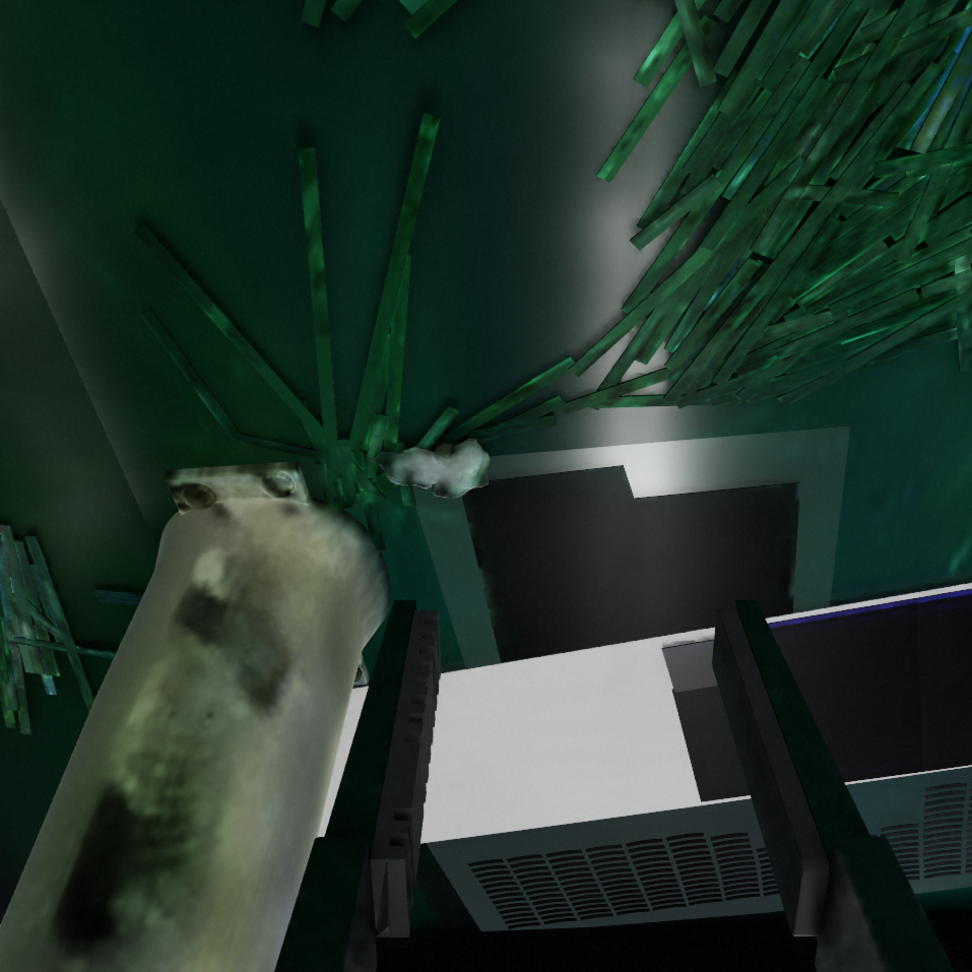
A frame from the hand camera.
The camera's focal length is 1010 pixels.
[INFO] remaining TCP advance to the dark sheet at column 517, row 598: 0.135 meters
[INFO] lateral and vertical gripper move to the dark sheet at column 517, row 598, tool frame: 0.010 meters left, 0.076 meters down
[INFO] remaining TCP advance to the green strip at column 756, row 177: 0.089 meters
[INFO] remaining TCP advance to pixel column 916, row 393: 0.112 meters
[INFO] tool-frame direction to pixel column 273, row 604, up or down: down
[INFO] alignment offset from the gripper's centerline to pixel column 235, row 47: 0.068 meters left, 0.087 meters up
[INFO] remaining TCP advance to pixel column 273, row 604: 0.088 meters
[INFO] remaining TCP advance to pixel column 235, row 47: 0.085 meters
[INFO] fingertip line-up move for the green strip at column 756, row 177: 0.043 meters right, 0.060 meters up
